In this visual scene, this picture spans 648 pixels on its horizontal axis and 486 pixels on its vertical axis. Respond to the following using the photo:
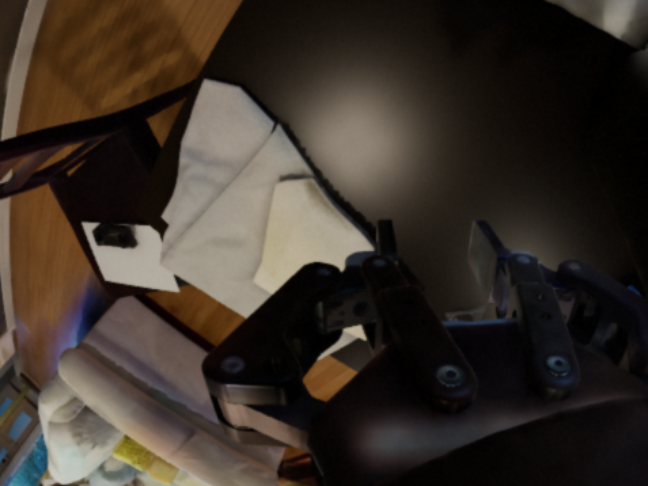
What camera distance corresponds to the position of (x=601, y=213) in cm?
33.1

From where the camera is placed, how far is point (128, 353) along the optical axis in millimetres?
1509

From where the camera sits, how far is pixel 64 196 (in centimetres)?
91.7

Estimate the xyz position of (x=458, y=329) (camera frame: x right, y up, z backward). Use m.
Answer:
(0.035, -0.024, -0.095)

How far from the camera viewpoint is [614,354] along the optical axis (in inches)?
3.76

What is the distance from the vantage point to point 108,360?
4.684 feet

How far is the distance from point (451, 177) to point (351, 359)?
301 millimetres

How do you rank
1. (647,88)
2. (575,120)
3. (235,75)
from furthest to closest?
(235,75)
(575,120)
(647,88)

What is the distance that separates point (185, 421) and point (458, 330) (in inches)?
65.73

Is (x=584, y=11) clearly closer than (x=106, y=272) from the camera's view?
Yes

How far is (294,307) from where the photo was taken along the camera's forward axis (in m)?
0.103

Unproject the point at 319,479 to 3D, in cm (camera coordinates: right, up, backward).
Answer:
(-0.2, -5.3, -7.3)

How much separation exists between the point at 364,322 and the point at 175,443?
1593 millimetres

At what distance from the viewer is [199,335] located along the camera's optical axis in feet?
6.000

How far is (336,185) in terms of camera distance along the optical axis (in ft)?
1.265

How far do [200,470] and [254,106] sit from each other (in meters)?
1.558

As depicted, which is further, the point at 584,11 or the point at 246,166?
the point at 246,166
